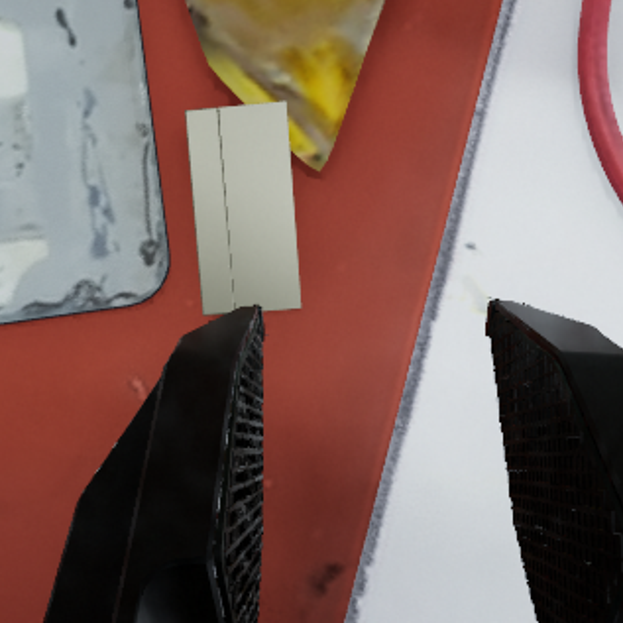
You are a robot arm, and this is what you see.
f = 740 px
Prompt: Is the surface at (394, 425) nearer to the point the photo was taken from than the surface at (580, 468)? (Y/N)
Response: N.

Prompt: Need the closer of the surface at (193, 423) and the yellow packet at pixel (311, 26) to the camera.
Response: The surface at (193, 423).

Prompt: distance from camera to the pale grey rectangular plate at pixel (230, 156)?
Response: 0.148m.

